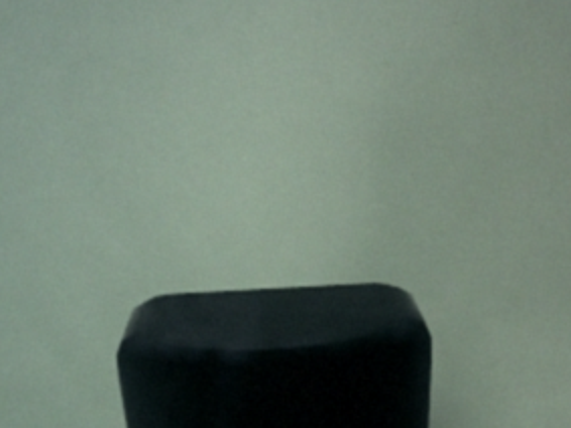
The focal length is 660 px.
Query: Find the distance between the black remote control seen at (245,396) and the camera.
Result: 6.8 cm
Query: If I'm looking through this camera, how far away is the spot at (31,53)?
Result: 15.5 cm
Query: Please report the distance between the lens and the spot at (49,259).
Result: 15.8 cm
